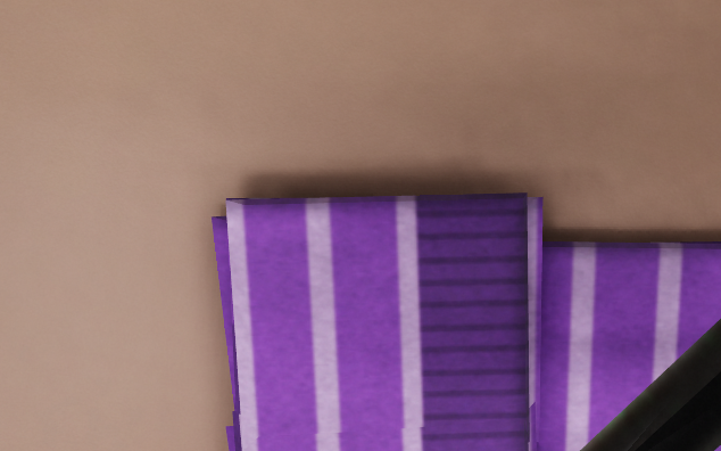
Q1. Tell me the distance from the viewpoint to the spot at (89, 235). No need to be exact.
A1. 30 cm

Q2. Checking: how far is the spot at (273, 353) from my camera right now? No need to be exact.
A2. 28 cm

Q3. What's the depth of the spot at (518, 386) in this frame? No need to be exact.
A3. 28 cm

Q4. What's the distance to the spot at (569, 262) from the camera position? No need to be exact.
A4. 28 cm

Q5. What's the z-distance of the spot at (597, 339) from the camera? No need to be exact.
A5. 28 cm

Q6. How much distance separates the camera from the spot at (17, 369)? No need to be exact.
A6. 31 cm

